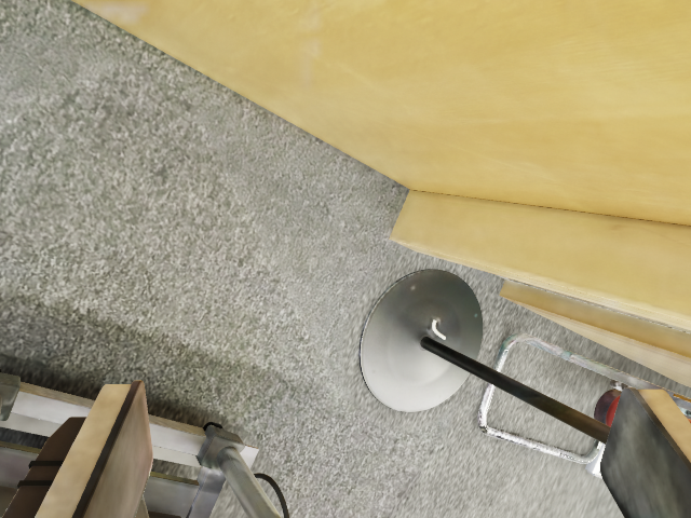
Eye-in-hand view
the depth at the stand at pixel (404, 339) in feet?
4.4
Is the spot at pixel (645, 26) less than 2 feet from the camera? Write 1 for yes and 0 for no.
1
If I drew a straight line from the spot at pixel (424, 243) to the stand at pixel (404, 339), how long would it be in feet?
0.9
Of the spot at pixel (327, 366) and the spot at pixel (482, 428), which sits deeper in the scene?
spot at pixel (482, 428)
What depth would a depth sensor at the camera report for the spot at pixel (629, 381) in feet?
3.9
which one closer to camera, the spot at pixel (424, 243) or the spot at pixel (430, 375)?
spot at pixel (424, 243)
The spot at pixel (627, 325) to the spot at pixel (327, 366), how far in feet?
2.0
Estimate the camera's range to the spot at pixel (627, 325). (Unit: feet)
3.8
